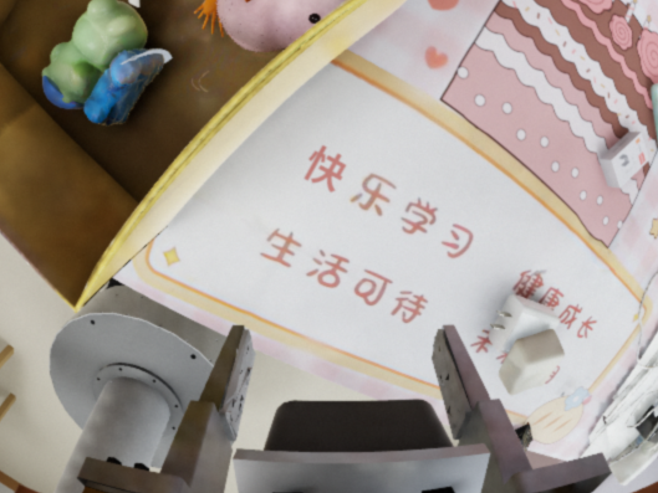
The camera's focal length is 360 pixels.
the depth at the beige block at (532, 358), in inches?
approx. 9.2 inches
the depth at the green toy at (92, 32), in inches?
approx. 5.9 inches
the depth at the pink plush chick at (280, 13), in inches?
approx. 5.7 inches
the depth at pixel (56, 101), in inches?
approx. 6.4 inches
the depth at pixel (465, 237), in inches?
approx. 10.0 inches
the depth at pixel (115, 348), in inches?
approx. 27.1 inches
